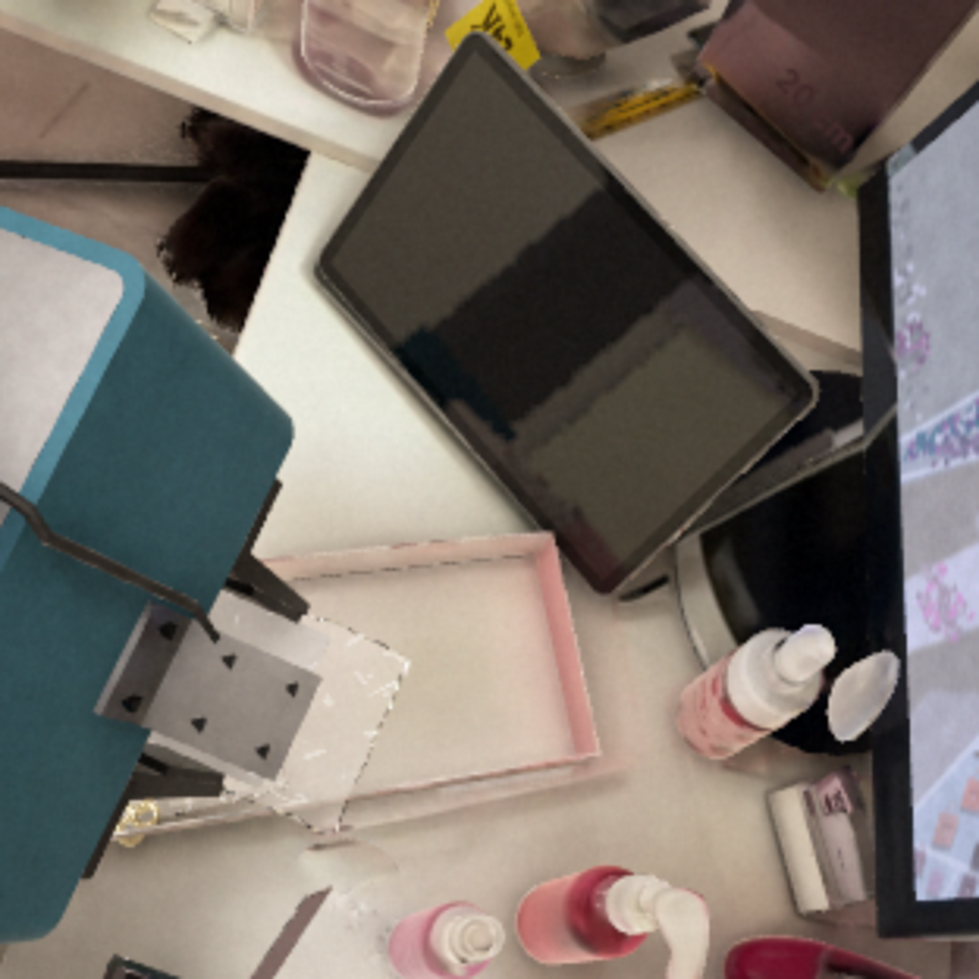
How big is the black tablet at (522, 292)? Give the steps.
True size ≈ 25.7 cm
Endpoints: (389, 151), (717, 498)
Apparent size = √((717 - 389)² + (498 - 151)²) = 477 px
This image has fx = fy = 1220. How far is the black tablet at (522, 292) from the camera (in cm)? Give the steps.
Distance from the camera = focal length × true size / apparent size = 1220 × 25.7 / 477 = 65.7 cm
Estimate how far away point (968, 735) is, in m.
0.57
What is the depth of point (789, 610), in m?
0.70
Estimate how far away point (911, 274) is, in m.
0.68
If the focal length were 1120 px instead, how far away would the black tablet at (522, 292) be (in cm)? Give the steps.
Distance from the camera = focal length × true size / apparent size = 1120 × 25.7 / 477 = 60.3 cm
